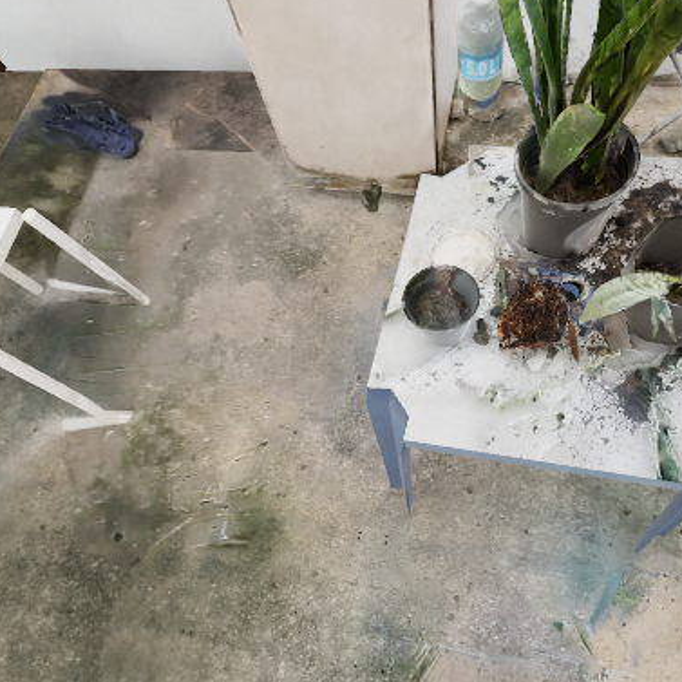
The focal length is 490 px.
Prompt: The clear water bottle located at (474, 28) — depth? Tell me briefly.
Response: Somewhere near 5.7 ft.

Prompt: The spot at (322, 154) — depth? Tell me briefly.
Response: Somewhere near 5.8 ft.

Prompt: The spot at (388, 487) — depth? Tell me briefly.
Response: Somewhere near 4.5 ft.

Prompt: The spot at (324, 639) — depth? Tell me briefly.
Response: Somewhere near 4.0 ft.

